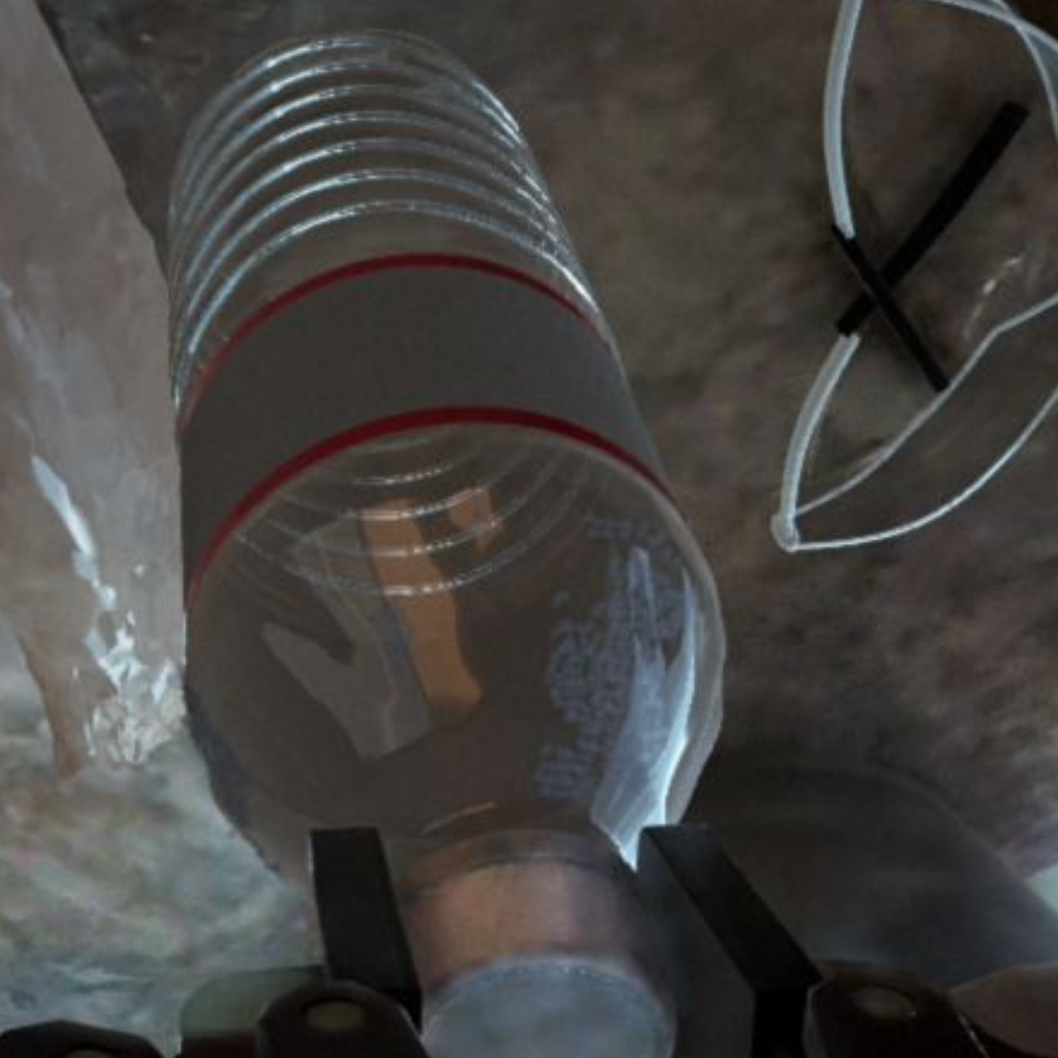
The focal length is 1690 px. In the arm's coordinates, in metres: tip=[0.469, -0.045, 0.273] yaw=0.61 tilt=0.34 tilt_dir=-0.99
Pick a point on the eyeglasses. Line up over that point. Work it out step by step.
Eyeglasses: pixel (1051, 328)
Where the gripper would land: (339, 89)
Gap right in the picture ≈ 0.172 m
Gap up in the picture ≈ -0.046 m
Picture right, in the arm's axes = (cos(yaw), sin(yaw)) = (cos(0.61), sin(0.61)) = (0.820, 0.573)
Picture up, in the arm's axes = (-sin(yaw), cos(yaw)) = (-0.573, 0.820)
Move = gap right × picture right + gap up × picture up = 0.172 × (0.820, 0.573) + (-0.046) × (-0.573, 0.820) = (0.167, 0.061) m
Goal = tip + move = (0.469, -0.045) + (0.167, 0.061) = (0.636, 0.016) m
Distance to move = √(0.167² + 0.061²) = 0.178 m
Lined up before the move (within 0.02 m)? 0.178 ≥ 0.02, so no
